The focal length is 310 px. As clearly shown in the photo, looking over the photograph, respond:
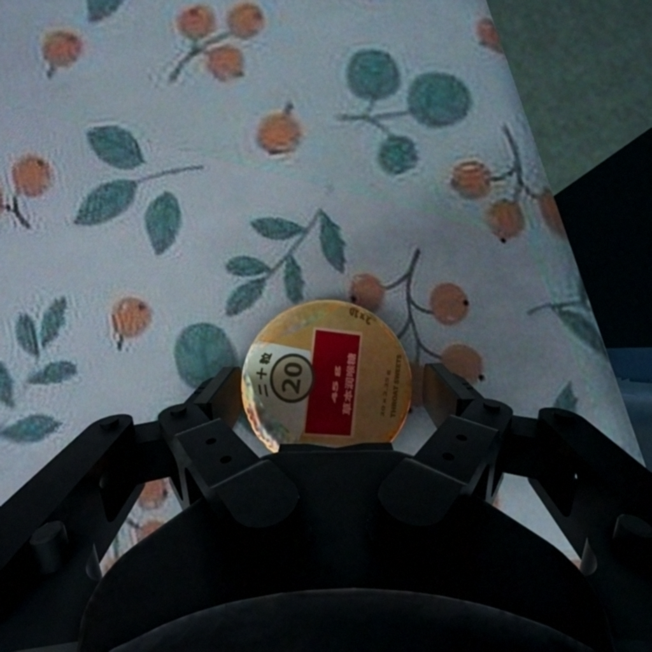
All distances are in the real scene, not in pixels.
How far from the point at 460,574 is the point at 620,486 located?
4.5cm

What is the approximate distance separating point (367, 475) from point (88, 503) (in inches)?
2.63

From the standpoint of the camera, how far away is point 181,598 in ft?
0.157

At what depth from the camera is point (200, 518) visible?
0.202 ft

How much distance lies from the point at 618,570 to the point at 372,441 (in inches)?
3.22

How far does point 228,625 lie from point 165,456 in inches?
3.42

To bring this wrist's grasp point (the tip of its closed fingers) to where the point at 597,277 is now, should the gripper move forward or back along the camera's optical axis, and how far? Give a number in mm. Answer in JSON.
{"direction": "forward", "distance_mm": 103}

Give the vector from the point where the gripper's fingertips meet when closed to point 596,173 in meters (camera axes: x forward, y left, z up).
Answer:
(0.078, -0.198, 0.139)

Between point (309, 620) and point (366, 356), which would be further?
point (366, 356)

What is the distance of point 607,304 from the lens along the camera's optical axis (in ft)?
0.833

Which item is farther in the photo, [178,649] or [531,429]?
[531,429]

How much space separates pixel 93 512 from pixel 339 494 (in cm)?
6.1

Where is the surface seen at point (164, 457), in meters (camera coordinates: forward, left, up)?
(0.096, 0.050, -0.041)

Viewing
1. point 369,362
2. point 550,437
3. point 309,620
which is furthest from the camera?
point 369,362

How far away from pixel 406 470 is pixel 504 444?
0.052 metres

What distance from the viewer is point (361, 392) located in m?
0.133

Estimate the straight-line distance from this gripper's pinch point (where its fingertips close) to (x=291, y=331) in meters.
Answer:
0.034

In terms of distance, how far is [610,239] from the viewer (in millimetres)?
235

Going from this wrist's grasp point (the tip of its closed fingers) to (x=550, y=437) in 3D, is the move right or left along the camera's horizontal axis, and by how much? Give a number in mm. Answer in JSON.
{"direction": "right", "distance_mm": 61}

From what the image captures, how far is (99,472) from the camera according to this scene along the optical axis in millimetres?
78

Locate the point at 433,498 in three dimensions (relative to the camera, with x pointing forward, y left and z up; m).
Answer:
(0.055, -0.019, -0.031)

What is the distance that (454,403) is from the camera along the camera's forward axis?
10.9 centimetres

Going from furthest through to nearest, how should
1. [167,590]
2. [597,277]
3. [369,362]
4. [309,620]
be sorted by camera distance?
1. [597,277]
2. [369,362]
3. [167,590]
4. [309,620]

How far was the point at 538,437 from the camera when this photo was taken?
91mm

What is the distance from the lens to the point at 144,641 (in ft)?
0.081

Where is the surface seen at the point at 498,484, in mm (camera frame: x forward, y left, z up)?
(94, -52, -48)
